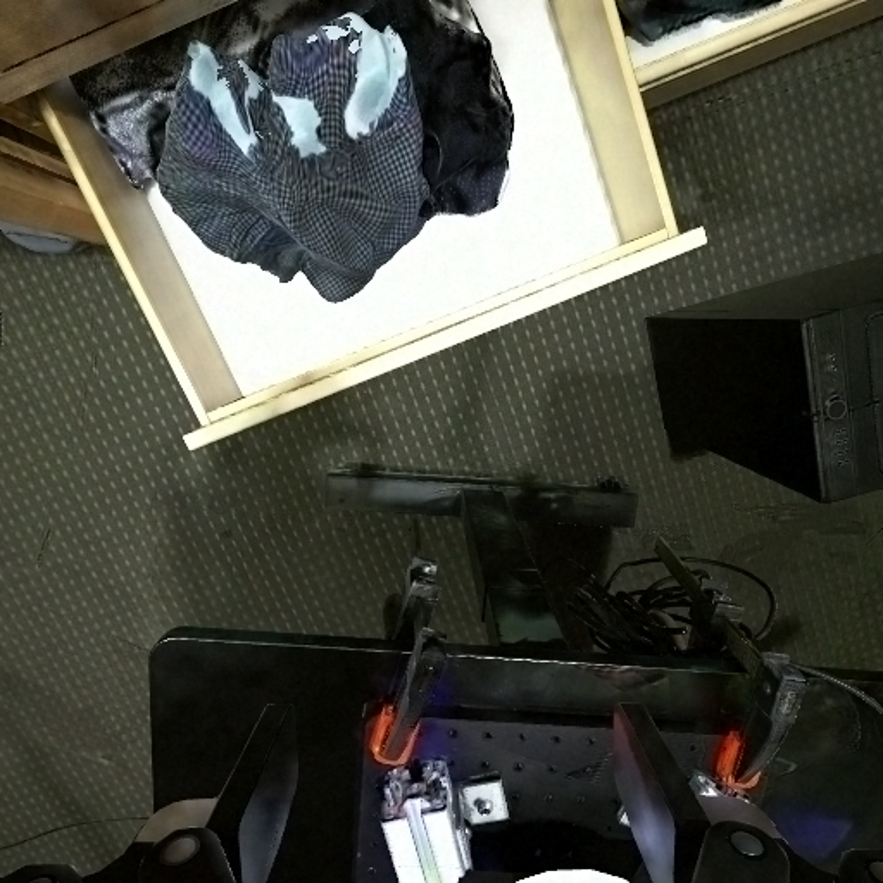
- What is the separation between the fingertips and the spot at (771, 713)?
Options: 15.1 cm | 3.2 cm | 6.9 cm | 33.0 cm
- 33.0 cm
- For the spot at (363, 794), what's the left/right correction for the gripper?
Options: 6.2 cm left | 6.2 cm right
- 6.2 cm left
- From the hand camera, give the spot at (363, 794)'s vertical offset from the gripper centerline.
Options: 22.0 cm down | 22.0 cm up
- 22.0 cm down
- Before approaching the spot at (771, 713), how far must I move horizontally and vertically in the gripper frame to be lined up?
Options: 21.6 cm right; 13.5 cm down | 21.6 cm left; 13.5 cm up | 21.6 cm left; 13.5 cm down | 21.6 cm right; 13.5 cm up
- 21.6 cm right; 13.5 cm down
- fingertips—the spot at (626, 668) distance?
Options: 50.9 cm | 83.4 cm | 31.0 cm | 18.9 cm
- 31.0 cm
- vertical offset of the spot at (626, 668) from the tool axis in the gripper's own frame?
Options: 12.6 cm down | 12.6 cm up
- 12.6 cm down
